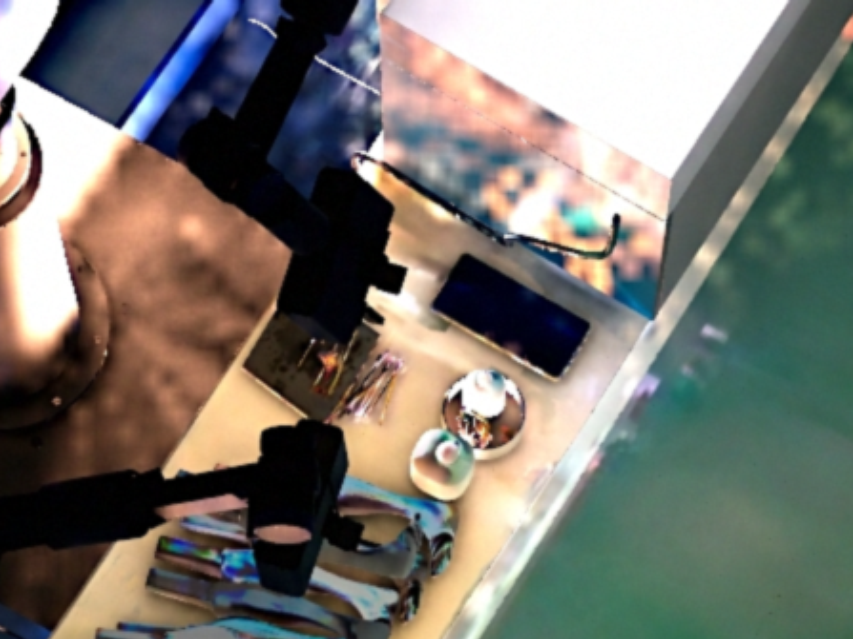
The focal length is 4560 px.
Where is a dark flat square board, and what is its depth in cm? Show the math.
Location: (292, 359)
Edges: (265, 330), (354, 381)
Span in pixels = √((354 - 265)² + (381 - 330)²) = 103 px
True span ≈ 10.8 cm
Depth = focal length × true span / span in pixels = 4560 × 10.8 / 103 = 478.1 cm
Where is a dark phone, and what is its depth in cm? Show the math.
Location: (518, 313)
Edges: (444, 279), (577, 354)
Span in pixels = √((577 - 444)² + (354 - 279)²) = 153 px
True span ≈ 15.9 cm
Depth = focal length × true span / span in pixels = 4560 × 15.9 / 153 = 473.9 cm
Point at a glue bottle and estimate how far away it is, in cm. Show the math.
Location: (453, 475)
Edges: (414, 449), (470, 478)
Span in pixels = √((470 - 414)² + (478 - 449)²) = 63 px
True span ≈ 6.6 cm
Depth = focal length × true span / span in pixels = 4560 × 6.6 / 63 = 477.7 cm
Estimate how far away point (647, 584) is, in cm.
463.7
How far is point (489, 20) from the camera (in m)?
4.414
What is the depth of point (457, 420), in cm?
468.5
